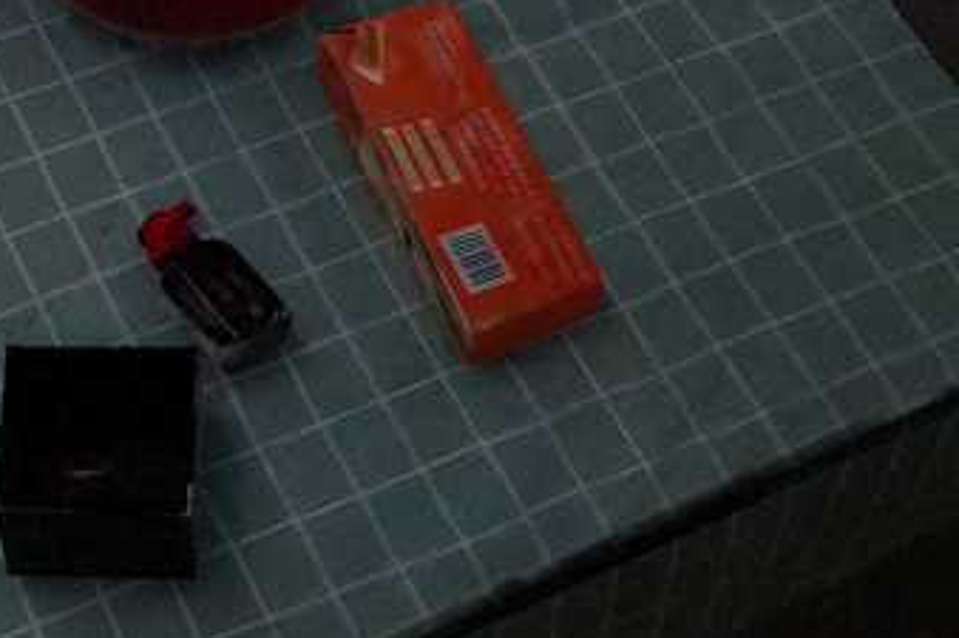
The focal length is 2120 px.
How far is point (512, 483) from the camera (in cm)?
119.9
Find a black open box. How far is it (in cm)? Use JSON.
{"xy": [69, 460], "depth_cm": 120.1}
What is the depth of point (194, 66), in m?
1.353
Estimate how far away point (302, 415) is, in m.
1.220
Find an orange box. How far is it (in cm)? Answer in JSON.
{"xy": [432, 165], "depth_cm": 126.3}
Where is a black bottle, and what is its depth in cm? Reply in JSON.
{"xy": [208, 307], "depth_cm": 121.1}
